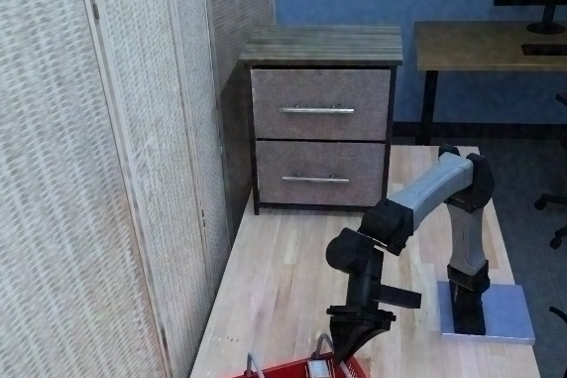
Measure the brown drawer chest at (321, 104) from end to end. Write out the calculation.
Physical size ≈ 53.4 cm
Endpoints: (319, 23), (324, 210)
Size in the image = √((324 − 319)² + (210 − 23)²) = 187 px
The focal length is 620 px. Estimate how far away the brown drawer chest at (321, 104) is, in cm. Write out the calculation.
Distance = focal length × physical size / size in the image = 620 × 53.4 / 187 = 177.0 cm
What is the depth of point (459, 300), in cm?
147.6
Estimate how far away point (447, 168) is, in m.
1.143
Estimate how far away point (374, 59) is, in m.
1.588
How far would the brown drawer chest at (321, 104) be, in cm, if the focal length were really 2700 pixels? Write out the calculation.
Distance = focal length × physical size / size in the image = 2700 × 53.4 / 187 = 771.0 cm
